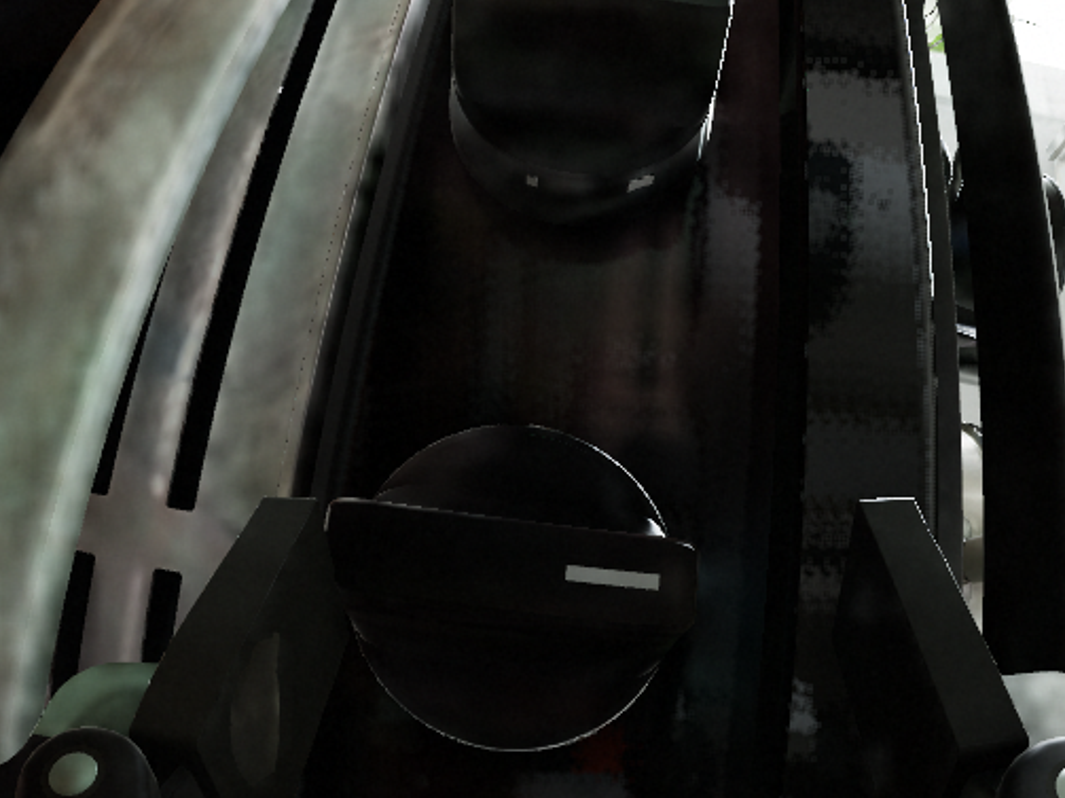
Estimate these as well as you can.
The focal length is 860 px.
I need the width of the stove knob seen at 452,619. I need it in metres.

Somewhere near 0.049 meters.

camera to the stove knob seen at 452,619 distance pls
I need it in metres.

The depth is 0.109 meters.

